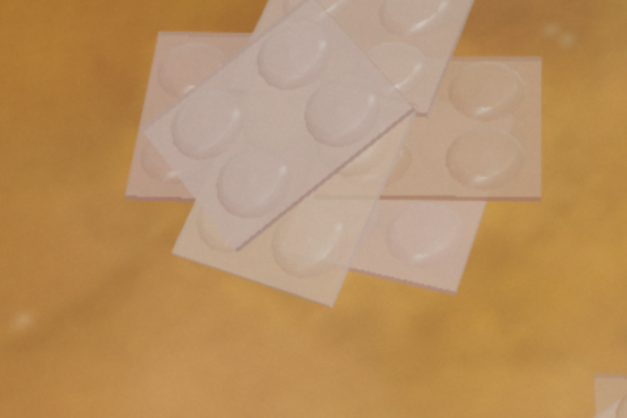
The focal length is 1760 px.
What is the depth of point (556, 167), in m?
0.280
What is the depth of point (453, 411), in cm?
25.5
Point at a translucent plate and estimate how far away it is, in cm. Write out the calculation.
Pixel: (279, 92)
Endpoints: (188, 190), (364, 51)
Size in pixels = √((364 - 188)² + (190 - 51)²) = 224 px
True size ≈ 3.5 cm
Distance = focal length × true size / size in pixels = 1760 × 3.5 / 224 = 27.5 cm
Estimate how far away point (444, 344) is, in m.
0.262
